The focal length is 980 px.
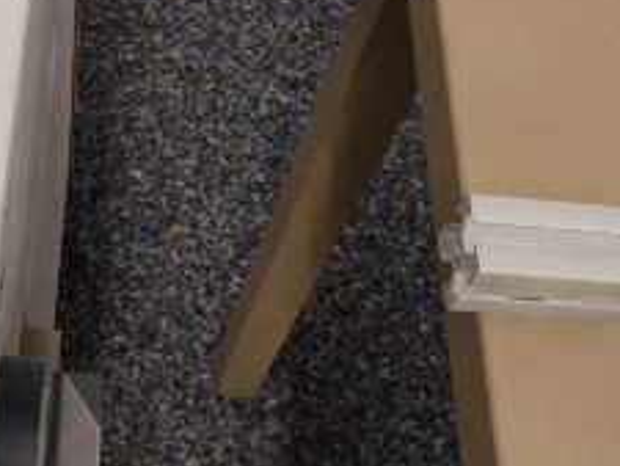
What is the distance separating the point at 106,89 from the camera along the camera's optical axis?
84.0 cm

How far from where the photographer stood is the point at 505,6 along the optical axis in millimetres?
284

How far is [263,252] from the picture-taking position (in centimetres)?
57.6

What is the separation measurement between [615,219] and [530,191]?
1.13 inches

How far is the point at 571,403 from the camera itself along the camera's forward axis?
22.6 cm

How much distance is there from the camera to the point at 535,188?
0.25 m

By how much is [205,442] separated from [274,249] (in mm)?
223

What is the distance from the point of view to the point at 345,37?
1.401 ft

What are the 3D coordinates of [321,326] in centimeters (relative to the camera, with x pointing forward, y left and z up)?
(77.5, -0.8, -7.3)

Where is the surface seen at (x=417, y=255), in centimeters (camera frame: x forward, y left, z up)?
(82.9, -8.7, -1.9)

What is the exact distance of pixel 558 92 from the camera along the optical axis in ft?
0.89

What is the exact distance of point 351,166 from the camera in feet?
1.54

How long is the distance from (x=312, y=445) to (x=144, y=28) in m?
0.40

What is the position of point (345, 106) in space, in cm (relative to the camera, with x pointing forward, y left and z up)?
(42.9, -1.5, 5.4)

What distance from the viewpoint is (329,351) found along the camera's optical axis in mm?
766

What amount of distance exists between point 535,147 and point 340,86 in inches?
7.03

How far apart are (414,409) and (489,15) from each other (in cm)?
51.6
